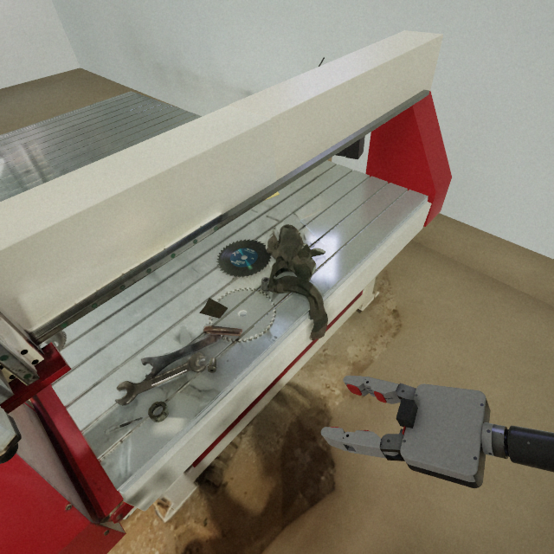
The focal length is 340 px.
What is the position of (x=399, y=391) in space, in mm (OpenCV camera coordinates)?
(234, 219, 648)

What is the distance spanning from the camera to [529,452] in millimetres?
474

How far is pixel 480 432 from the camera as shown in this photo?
52.3cm

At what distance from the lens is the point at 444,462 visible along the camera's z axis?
51.5cm

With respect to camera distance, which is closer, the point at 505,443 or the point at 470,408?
the point at 505,443

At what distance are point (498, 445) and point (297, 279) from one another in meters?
0.661

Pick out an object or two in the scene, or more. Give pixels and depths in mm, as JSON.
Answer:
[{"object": "open-end wrench", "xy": [132, 393], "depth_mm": 837}, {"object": "blue black saw blade", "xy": [255, 258], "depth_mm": 1152}, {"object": "dark olive cloth", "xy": [290, 248], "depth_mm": 1108}, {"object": "dark flat wrench", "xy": [161, 363], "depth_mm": 893}]

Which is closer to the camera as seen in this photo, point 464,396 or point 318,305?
point 464,396

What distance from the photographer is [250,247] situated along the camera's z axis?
1195mm

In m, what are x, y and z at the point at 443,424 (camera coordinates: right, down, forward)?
(0.274, 0.243, 0.559)

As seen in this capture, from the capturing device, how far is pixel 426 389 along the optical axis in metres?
0.621

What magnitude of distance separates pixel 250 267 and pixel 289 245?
5.84 inches

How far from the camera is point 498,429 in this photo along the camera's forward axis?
0.511 m

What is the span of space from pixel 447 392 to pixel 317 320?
0.471 metres

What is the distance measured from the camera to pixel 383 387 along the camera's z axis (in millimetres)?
673

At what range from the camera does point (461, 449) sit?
20.34 inches

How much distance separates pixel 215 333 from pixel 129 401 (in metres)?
0.264

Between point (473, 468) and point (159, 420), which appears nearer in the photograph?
point (473, 468)
